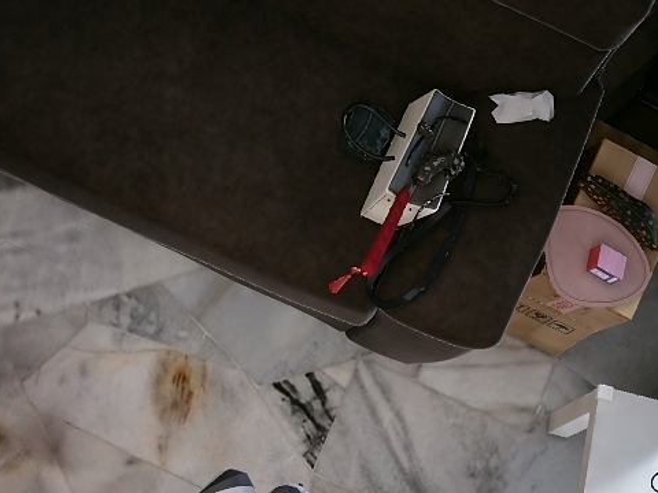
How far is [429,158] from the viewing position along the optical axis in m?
4.447

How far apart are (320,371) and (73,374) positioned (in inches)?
22.34

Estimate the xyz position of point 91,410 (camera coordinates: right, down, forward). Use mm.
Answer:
(-532, 366, 4807)

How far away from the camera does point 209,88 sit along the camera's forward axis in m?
4.565

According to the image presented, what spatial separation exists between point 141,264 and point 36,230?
25.1 centimetres

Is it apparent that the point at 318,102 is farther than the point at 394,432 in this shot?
No

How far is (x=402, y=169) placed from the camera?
4438mm

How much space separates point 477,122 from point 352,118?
267mm

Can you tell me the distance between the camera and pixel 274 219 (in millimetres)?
4536

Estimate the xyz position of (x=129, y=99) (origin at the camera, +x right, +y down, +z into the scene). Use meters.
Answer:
(-0.419, -0.310, 4.519)

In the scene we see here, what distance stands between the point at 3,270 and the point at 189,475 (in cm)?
62.4

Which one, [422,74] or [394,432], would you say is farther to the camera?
[394,432]

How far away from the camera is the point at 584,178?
468.3cm

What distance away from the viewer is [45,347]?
189.59 inches

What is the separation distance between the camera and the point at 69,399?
189.02 inches

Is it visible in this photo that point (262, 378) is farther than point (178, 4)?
Yes

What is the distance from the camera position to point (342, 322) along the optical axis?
15.862 ft
